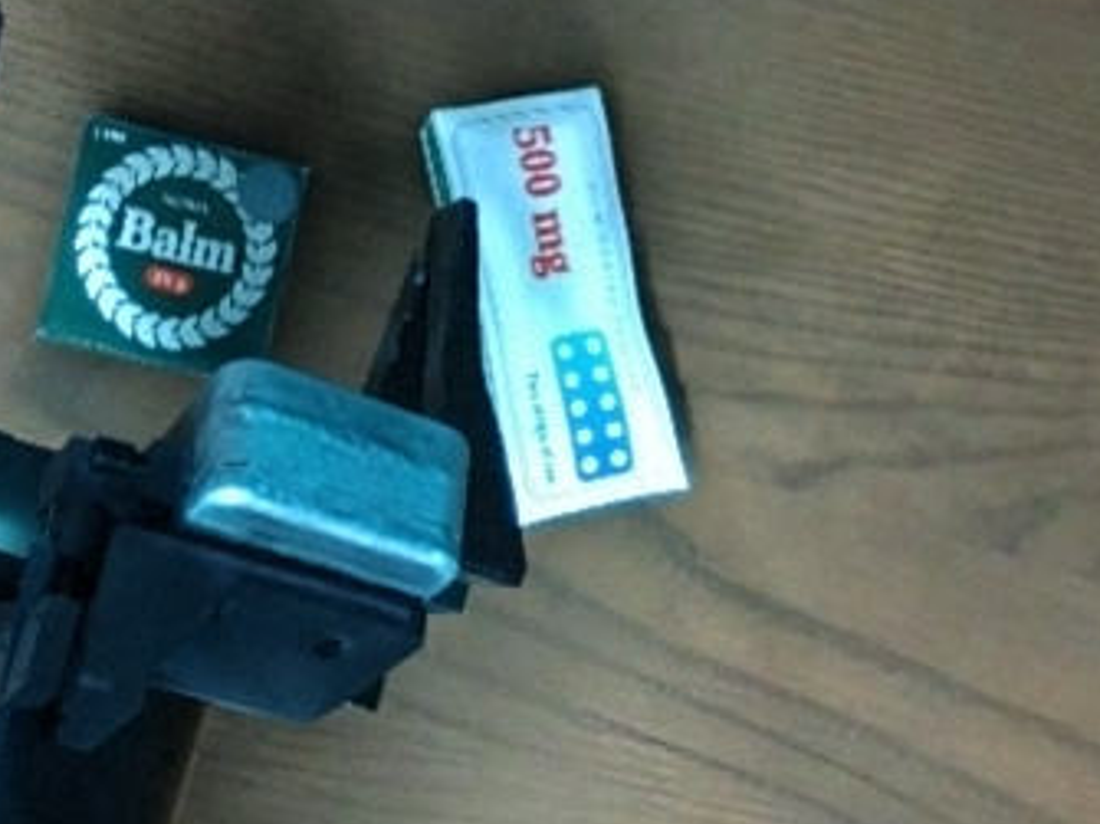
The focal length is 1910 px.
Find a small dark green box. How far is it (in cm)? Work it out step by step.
Location: (165, 224)
Edges: (59, 226), (282, 280)
Apparent span = √((282 − 59)² + (280 − 226)²) = 229 px
True span ≈ 6.3 cm
Depth = focal length × true span / apparent span = 1910 × 6.3 / 229 = 52.5 cm
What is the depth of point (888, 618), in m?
0.59
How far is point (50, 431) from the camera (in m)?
0.54
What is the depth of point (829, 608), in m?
0.59
